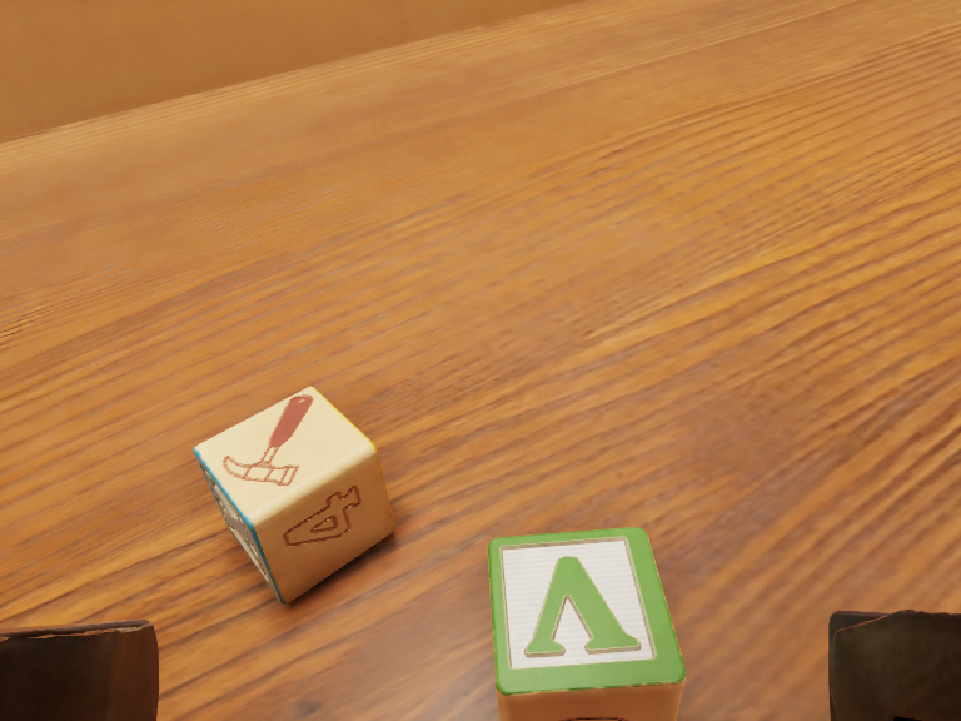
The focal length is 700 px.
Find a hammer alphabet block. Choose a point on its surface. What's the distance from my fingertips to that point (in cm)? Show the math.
Where the fingertips would meet: pixel (485, 680), depth ≈ 8.0 cm
Hammer alphabet block: pixel (312, 477), depth ≈ 14.3 cm
Ahead = object depth − fingertip depth = 14.3 − 8.0 = 6.3 cm
Right of the fingertips ≈ -3.4 cm
Down from the fingertips ≈ -1.3 cm
Distance = √(ahead² + right² + down²) = √(6.3² + (-3.4)² + (-1.3)²) = 7.3 cm
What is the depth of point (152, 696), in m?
0.08
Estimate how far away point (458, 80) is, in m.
0.45
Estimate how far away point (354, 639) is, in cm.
14.7
